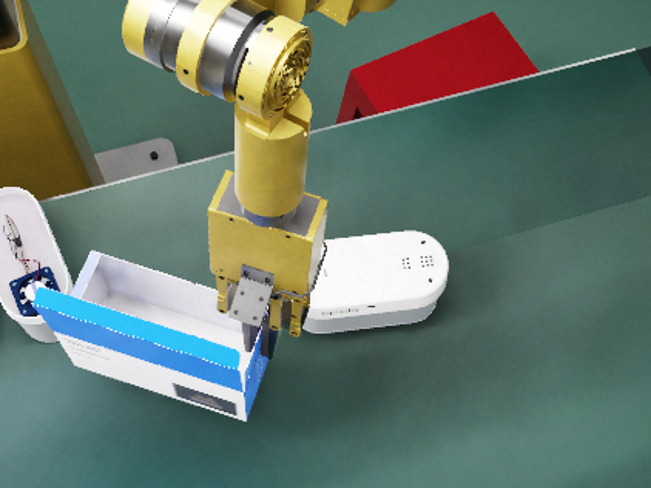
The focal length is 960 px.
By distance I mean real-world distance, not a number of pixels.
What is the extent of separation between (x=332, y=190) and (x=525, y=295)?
0.265 metres

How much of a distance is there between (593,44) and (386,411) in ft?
4.723

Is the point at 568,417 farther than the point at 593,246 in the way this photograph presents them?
No

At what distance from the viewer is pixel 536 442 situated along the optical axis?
1036 mm

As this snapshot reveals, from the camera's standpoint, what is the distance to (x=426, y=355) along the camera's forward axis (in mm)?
1082

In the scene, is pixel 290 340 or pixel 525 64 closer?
pixel 290 340

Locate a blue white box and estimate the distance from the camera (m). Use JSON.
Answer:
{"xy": [201, 368], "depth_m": 0.843}

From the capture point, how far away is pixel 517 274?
1.126 meters

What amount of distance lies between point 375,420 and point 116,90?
1348mm

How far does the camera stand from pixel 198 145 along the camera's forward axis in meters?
2.099

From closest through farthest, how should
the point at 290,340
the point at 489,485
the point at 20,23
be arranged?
1. the point at 489,485
2. the point at 290,340
3. the point at 20,23

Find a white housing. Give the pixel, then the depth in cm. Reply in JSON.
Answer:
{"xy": [37, 230], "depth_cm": 109.0}

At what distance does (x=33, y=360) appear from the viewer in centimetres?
108.7

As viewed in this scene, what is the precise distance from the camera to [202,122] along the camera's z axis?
2126mm

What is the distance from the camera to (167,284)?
951 millimetres

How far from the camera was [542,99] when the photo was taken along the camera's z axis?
4.059ft

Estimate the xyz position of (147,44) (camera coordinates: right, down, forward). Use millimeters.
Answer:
(-109, -122, 588)

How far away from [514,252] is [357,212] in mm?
195

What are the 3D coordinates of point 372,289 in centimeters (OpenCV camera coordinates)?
(5.0, 4.8, 102.1)
